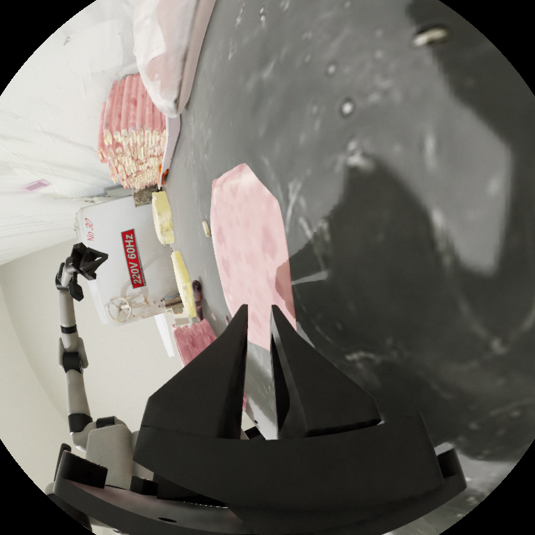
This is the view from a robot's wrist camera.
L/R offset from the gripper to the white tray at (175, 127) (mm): left 126
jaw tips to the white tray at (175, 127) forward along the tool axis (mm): 249
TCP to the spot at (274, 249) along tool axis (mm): 20
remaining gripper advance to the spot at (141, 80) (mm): 290
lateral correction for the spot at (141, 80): left
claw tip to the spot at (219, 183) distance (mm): 110
